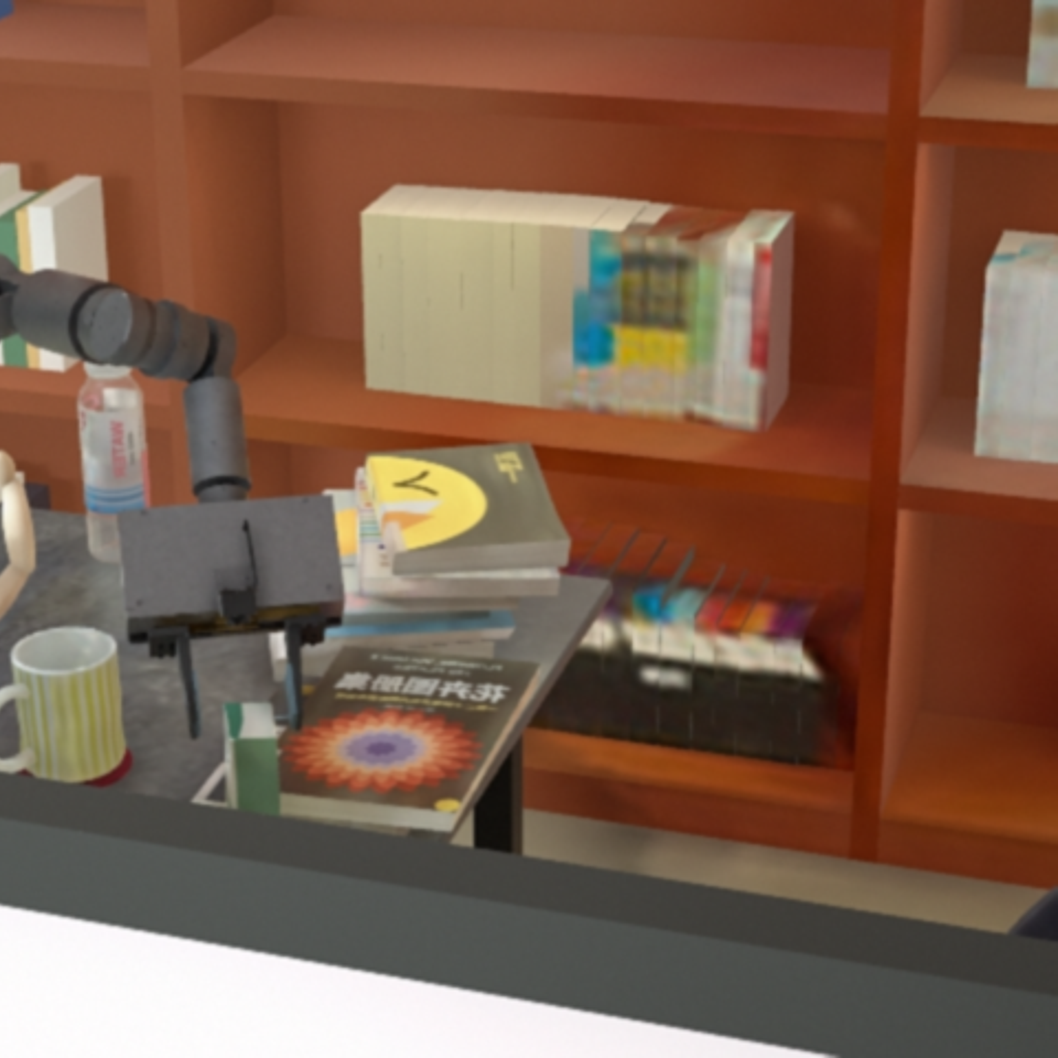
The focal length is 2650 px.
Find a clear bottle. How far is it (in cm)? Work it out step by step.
Position in the image: (109, 428)
Edge pixels: (83, 470), (147, 465)
Size in the image = sqrt((147 - 83)^2 + (470 - 465)^2) = 64 px
Real size: about 5.6 cm
Depth = focal length * real size / size in the image = 2650 * 5.6 / 64 = 231.9 cm
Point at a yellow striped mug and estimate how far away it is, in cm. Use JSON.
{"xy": [76, 664], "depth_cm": 202.9}
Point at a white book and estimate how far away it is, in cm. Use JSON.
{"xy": [519, 578], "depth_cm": 211.4}
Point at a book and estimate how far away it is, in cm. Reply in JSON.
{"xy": [400, 620], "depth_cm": 215.0}
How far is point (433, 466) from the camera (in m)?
2.27
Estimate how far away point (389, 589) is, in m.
2.12
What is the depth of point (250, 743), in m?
1.77
